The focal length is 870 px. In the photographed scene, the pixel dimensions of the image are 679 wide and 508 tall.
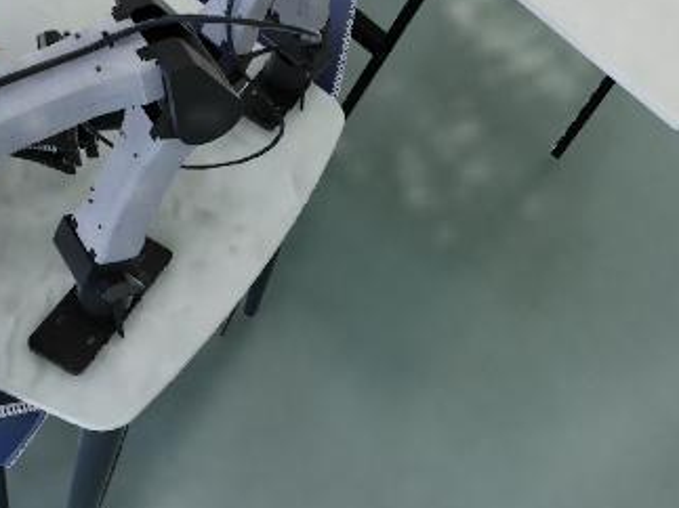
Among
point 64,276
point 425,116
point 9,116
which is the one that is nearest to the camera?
point 9,116

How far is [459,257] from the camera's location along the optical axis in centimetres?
222.5

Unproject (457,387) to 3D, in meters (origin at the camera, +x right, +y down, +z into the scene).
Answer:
(0.280, 0.313, 2.016)

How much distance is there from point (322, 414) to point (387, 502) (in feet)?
0.76

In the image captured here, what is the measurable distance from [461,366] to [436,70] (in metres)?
0.96

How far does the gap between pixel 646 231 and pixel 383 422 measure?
109.8 cm

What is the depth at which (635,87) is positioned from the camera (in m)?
1.60

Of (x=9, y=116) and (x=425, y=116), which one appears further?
(x=425, y=116)

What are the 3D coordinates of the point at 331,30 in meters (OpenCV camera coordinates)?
(-0.010, -0.374, 1.480)

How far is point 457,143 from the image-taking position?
2437 millimetres

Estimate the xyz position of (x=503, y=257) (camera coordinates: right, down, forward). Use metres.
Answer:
(0.438, 0.008, 2.274)

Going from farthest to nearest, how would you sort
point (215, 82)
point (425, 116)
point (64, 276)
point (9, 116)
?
1. point (425, 116)
2. point (64, 276)
3. point (215, 82)
4. point (9, 116)

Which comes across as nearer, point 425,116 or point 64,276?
point 64,276

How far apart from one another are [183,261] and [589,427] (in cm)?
131.7

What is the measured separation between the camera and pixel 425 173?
233.9 centimetres

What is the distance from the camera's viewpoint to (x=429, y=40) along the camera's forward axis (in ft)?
8.62

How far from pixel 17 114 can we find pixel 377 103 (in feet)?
5.94

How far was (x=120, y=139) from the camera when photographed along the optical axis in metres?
0.83

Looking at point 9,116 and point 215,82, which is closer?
point 9,116

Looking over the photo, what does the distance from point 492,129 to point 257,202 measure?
1.45m

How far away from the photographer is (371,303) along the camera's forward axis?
206.3 cm

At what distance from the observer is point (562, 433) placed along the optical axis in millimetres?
2042

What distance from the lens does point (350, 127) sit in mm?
2337
